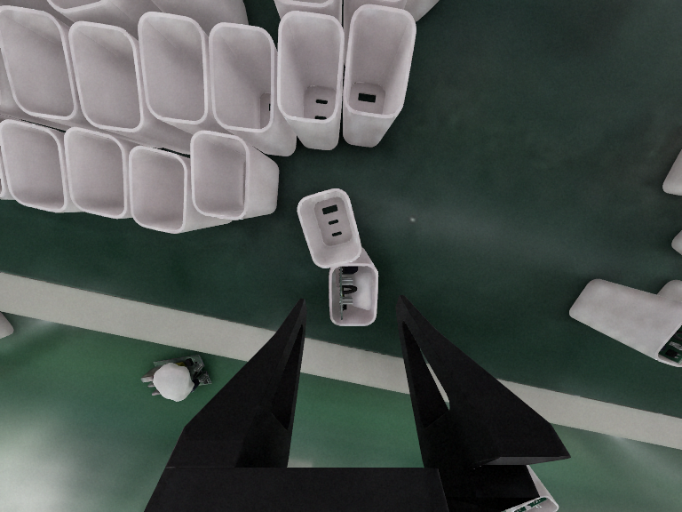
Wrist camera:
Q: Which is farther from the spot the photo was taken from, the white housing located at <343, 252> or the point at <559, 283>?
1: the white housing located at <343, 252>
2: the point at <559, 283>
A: 2
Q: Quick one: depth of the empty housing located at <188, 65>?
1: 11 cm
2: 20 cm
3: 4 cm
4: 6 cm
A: 1
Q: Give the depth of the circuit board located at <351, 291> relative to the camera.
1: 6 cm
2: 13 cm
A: 2
